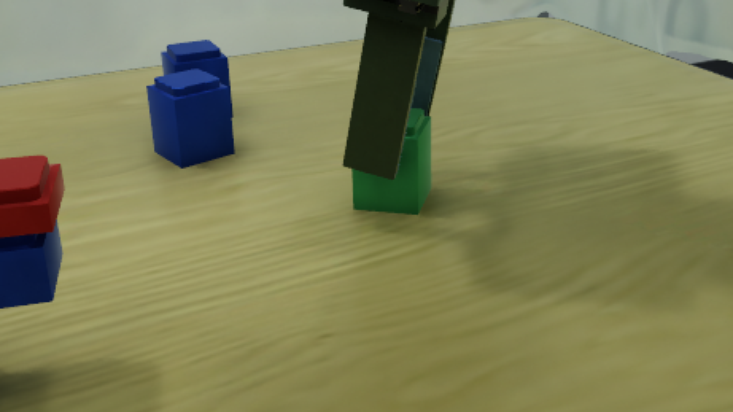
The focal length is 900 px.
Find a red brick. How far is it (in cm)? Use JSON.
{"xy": [2, 202], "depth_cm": 26.7}
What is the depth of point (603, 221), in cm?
41.9
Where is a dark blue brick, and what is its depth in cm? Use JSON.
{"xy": [191, 118], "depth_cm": 47.1}
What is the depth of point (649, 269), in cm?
37.8
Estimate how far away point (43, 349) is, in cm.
32.2
